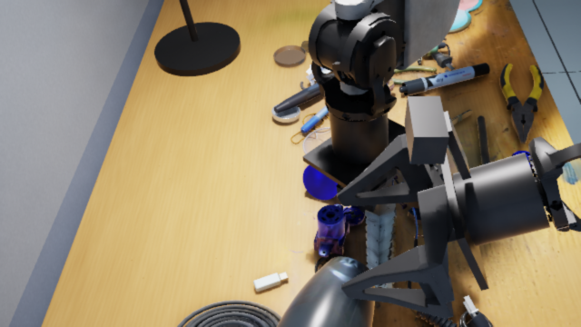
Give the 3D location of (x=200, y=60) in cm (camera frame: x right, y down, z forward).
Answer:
(-14.0, -16.0, 93.1)

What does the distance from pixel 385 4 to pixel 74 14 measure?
43.2cm

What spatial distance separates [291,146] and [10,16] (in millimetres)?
362

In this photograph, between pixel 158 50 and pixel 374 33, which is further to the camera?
pixel 158 50

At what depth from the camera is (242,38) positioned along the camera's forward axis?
99.3 centimetres

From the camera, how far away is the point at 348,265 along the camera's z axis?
56.2 cm

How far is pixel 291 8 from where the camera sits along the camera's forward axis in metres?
1.048

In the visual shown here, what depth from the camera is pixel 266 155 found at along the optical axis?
78.2 cm

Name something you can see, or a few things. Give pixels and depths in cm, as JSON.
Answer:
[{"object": "round lid", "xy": [292, 52], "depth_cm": 94.6}, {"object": "blue-purple motor housing", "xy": [332, 214], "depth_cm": 65.7}, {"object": "white plug", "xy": [270, 282], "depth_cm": 63.0}]

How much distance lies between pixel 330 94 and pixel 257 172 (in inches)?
8.63

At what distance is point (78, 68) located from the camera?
0.785 m

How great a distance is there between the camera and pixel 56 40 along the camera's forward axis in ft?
2.391

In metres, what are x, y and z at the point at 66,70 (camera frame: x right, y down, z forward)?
(-0.281, -0.117, 0.752)

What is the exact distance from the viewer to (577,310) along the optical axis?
581 millimetres

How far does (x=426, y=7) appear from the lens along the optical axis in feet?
1.796

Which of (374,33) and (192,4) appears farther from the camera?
(192,4)

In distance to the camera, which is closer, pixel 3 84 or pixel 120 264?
pixel 3 84

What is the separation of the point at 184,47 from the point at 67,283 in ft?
1.432
